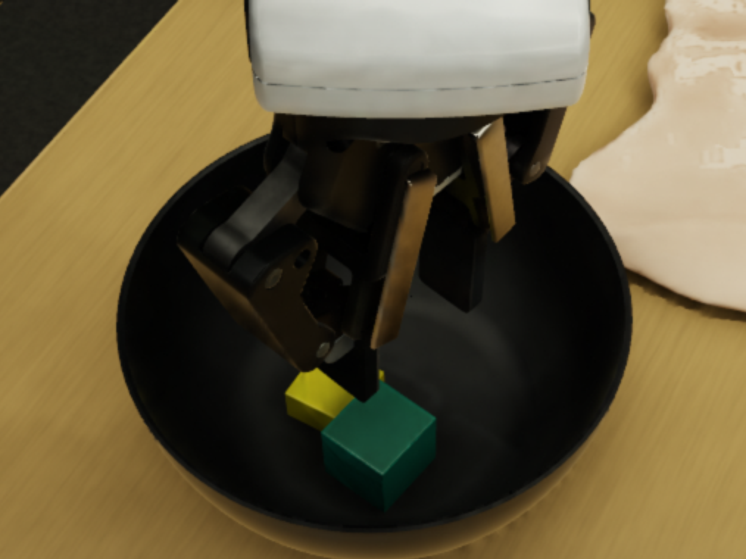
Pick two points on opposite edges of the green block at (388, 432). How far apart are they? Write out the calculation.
Actual size: about 4.0 cm
Edges: (342, 483), (416, 403)
Size in pixels = sqrt((416 - 342)^2 + (483 - 403)^2) = 109 px
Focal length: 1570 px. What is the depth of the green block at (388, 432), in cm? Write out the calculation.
Depth = focal length * actual size / size in pixels = 1570 * 4.0 / 109 = 57.6 cm
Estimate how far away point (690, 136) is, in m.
0.64
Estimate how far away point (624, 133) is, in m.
0.64
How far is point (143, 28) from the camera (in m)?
2.06
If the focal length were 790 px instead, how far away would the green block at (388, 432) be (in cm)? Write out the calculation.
Depth = focal length * actual size / size in pixels = 790 * 4.0 / 109 = 29.0 cm
